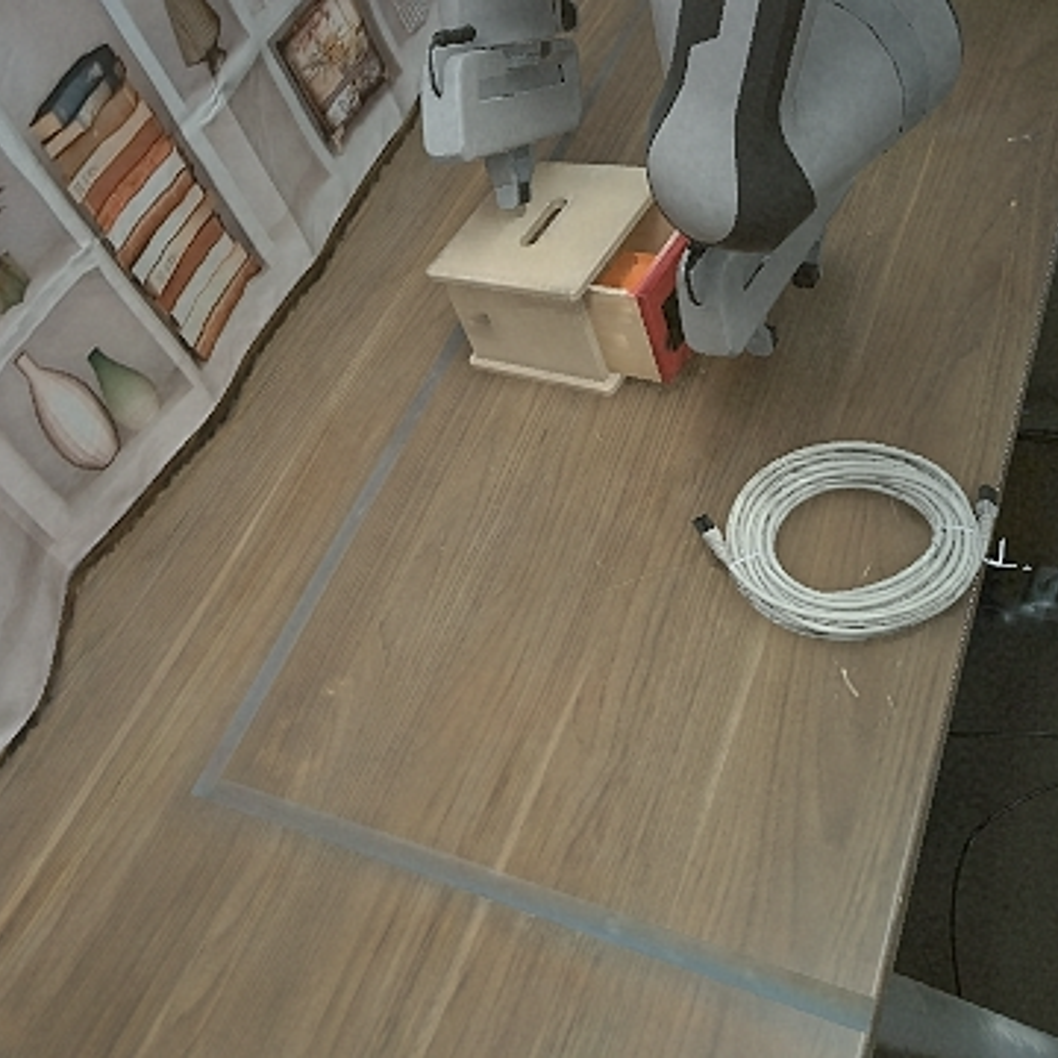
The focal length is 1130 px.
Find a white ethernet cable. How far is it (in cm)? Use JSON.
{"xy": [803, 603], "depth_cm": 70.0}
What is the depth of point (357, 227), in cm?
123.0
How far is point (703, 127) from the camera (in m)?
0.558
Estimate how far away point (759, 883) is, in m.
0.622
